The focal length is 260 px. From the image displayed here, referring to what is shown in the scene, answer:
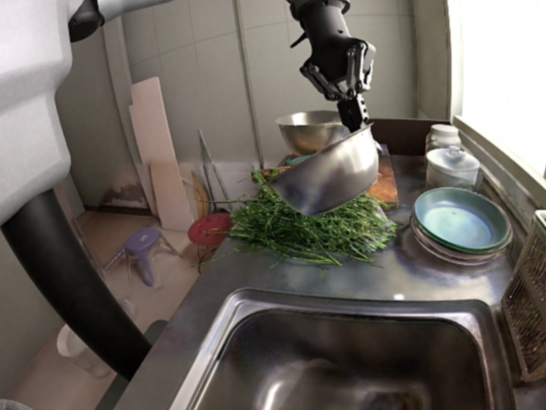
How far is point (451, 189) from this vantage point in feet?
1.524

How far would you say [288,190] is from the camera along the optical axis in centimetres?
30.5

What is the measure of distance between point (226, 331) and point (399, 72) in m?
1.395

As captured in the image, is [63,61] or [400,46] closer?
[63,61]

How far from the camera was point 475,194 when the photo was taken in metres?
0.433

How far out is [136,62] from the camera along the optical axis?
1552 mm

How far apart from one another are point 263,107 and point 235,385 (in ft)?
4.700

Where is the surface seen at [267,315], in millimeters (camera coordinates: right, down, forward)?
(-10, 170, 380)

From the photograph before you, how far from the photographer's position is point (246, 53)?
4.361 feet

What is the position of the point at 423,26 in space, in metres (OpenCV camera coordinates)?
(0.669, -0.817, 0.862)

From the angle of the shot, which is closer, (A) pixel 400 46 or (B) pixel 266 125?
(A) pixel 400 46

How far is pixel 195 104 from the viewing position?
5.265 feet

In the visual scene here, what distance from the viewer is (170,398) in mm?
251

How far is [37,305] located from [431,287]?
1.957 m

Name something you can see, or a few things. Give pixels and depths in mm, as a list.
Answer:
- steel bowl [349,179]: 278 mm
- purple plastic stool [144,246]: 1485 mm
- teal bowl [444,209]: 462 mm

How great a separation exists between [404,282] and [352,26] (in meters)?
1.297

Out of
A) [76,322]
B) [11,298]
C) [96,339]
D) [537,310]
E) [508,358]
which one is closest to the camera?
[537,310]

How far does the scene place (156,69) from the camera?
1.543 metres
